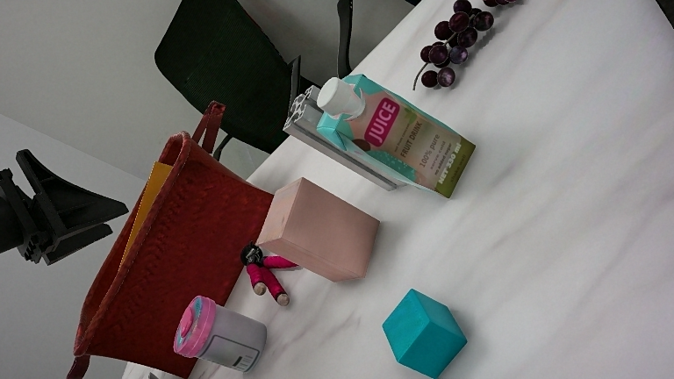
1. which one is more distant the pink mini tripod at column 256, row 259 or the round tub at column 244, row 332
the pink mini tripod
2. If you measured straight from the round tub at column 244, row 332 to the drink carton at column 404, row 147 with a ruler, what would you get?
approx. 33.3 cm
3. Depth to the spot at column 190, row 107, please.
approx. 194.1 cm
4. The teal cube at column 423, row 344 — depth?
approx. 36.2 cm
